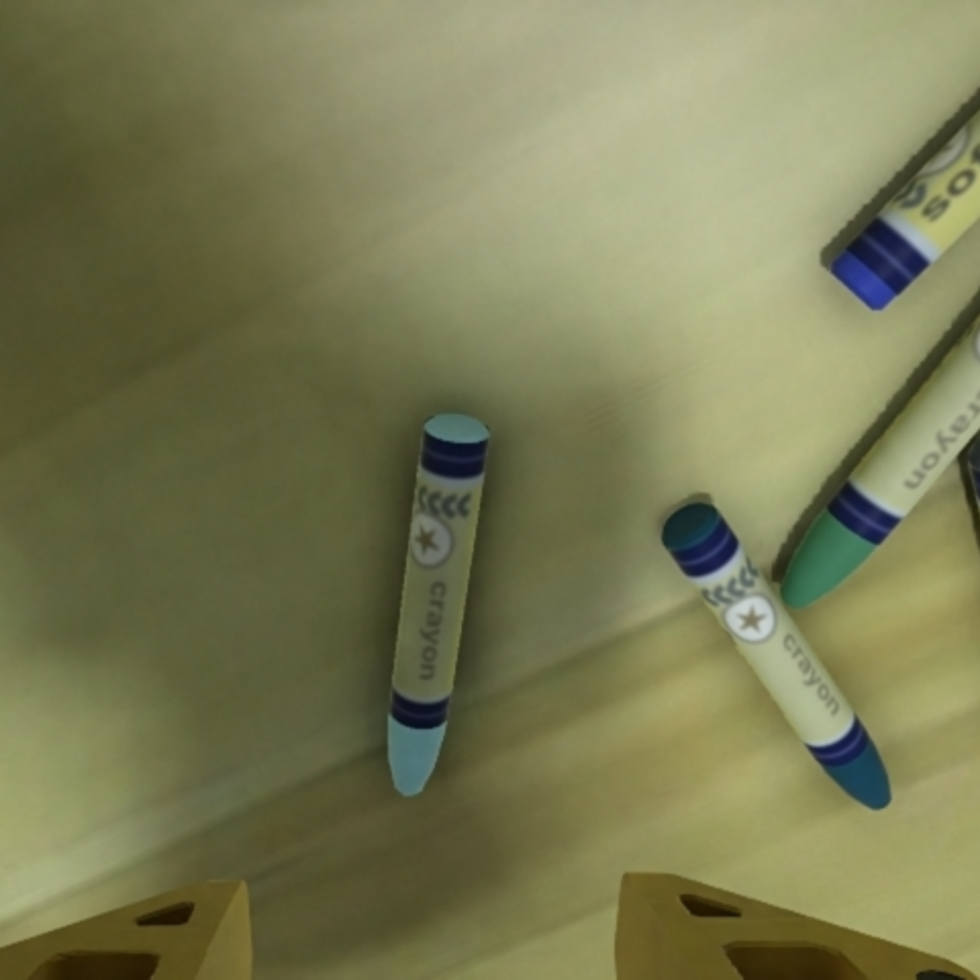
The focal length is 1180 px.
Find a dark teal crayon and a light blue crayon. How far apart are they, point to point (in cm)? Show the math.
Dark teal crayon: at (789, 672), depth ≈ 19.6 cm
Light blue crayon: at (454, 482), depth ≈ 17.9 cm
Difference in the image plane ≈ 6.5 cm
Depth difference = 19.6 − 17.9 = 1.7 cm
Distance = √(difference in the image plane² + depth difference²) = √(6.5² + 1.7²) = 6.7 cm
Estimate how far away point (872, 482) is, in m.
0.18
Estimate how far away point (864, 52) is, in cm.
16.2
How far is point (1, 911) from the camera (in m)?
0.23
